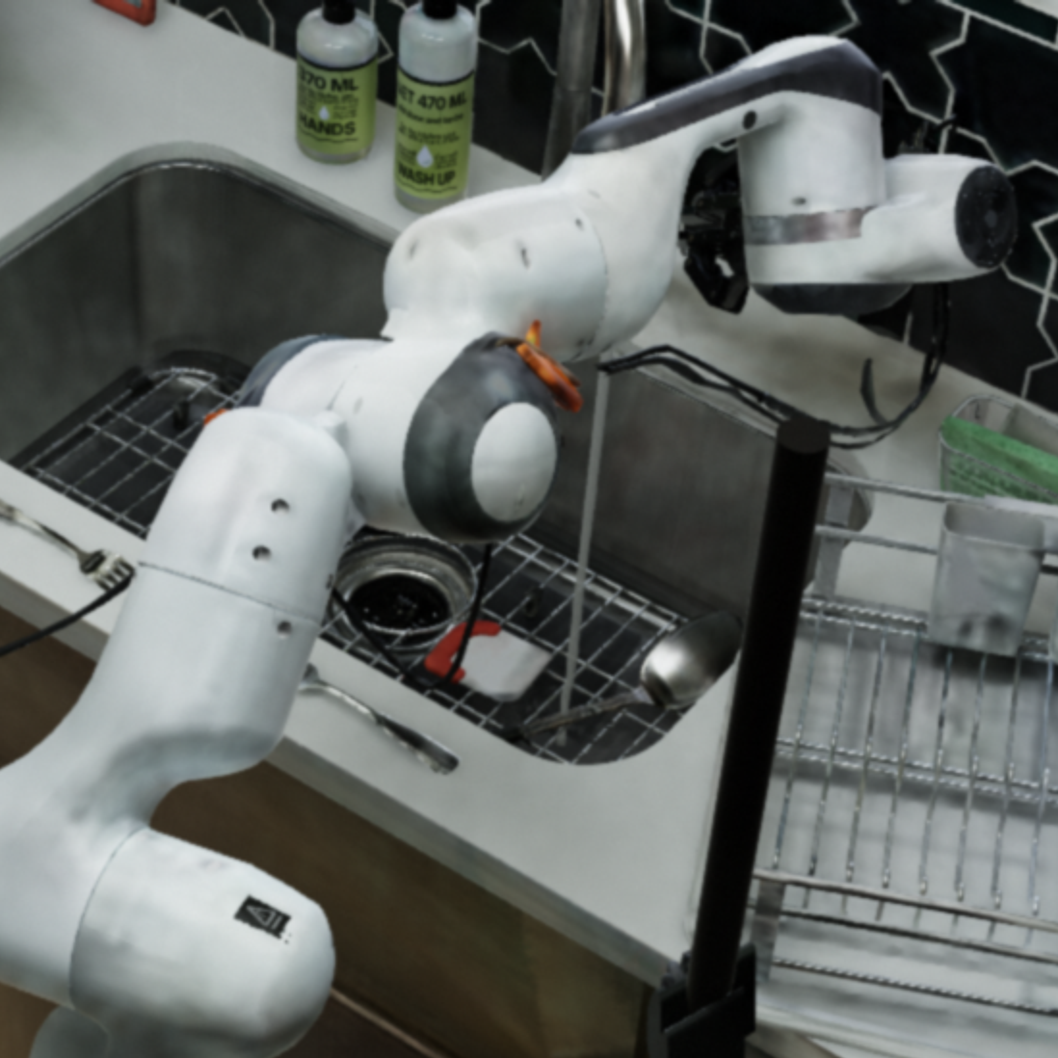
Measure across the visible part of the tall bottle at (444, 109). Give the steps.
Real size ≈ 6.0 cm
Endpoints: (397, 107), (471, 111)
Size in the image = sqrt((471 - 397)^2 + (111 - 107)^2) = 74 px
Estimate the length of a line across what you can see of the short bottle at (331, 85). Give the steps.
Real size ≈ 6.7 cm
Endpoints: (296, 85), (377, 87)
Size in the image = sqrt((377 - 296)^2 + (87 - 85)^2) = 81 px
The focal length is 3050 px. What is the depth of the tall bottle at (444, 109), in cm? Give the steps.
Depth = focal length * real size / size in the image = 3050 * 6.0 / 74 = 247.3 cm
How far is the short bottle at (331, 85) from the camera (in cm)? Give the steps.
Depth = focal length * real size / size in the image = 3050 * 6.7 / 81 = 252.3 cm
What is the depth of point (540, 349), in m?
1.77
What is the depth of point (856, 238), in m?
2.00
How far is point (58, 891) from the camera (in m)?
1.67
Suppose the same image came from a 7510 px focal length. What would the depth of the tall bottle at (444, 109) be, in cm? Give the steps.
Depth = focal length * real size / size in the image = 7510 * 6.0 / 74 = 608.9 cm
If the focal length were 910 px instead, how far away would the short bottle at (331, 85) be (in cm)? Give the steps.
Depth = focal length * real size / size in the image = 910 * 6.7 / 81 = 75.3 cm
